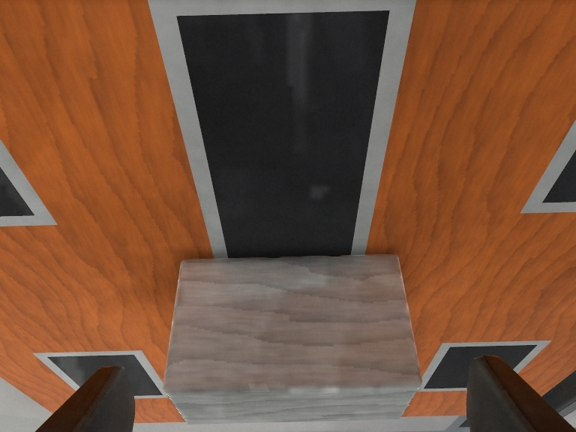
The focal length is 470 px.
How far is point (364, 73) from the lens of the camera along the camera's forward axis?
0.06 m

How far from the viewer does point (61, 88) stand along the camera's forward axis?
2.57 inches

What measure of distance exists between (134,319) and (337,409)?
5.9cm

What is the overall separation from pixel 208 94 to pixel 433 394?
152 millimetres

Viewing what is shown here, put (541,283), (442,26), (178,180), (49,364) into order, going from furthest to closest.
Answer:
1. (49,364)
2. (541,283)
3. (178,180)
4. (442,26)

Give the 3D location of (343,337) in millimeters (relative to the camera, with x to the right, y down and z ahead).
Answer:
(10, 23, 87)

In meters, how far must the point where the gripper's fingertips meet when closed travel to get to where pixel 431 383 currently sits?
0.09

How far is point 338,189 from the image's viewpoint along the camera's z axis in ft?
0.27

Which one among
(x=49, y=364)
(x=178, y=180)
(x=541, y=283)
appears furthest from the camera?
(x=49, y=364)

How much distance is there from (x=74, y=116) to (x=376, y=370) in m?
0.07

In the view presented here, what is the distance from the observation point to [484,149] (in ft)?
0.25

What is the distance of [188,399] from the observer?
0.09 m

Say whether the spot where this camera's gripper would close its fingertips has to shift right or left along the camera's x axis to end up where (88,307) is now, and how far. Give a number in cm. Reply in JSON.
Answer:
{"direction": "left", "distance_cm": 5.2}

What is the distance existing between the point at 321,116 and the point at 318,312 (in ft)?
0.13

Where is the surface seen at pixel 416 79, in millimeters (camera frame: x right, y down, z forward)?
(18, -19, 65)

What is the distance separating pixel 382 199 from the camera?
0.281 ft

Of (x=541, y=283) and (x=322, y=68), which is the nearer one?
(x=322, y=68)

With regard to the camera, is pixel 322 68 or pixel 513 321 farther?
pixel 513 321

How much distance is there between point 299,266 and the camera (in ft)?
0.32

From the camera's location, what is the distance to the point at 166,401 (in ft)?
0.58

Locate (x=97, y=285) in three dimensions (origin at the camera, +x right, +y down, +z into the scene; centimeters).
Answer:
(-4.4, 1.6, 10.8)

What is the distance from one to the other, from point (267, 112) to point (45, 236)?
0.05m

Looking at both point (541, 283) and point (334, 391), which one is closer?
point (334, 391)

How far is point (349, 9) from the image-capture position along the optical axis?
2.25 inches

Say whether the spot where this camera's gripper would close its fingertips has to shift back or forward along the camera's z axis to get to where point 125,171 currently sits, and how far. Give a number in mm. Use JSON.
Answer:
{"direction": "back", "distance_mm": 21}

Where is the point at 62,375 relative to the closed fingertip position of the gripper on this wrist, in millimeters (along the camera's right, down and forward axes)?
(-75, 17, 53)
